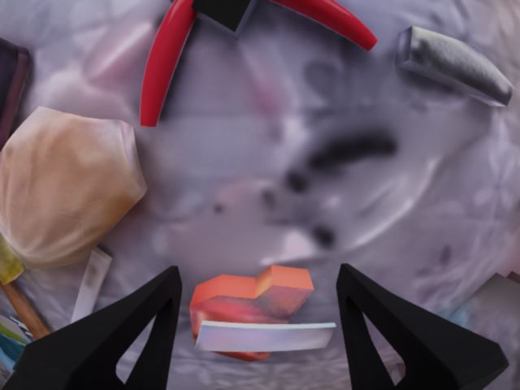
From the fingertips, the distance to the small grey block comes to 12.6 centimetres.
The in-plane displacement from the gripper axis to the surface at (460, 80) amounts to 9.0 centimetres to the right and 9.0 centimetres up.
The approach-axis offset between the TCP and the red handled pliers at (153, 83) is 1.3 centimetres.
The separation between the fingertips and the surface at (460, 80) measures 12.8 centimetres.
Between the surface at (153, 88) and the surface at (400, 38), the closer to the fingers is the surface at (153, 88).
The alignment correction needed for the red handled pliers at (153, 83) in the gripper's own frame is 3.9 centimetres to the left and 8.1 centimetres up.
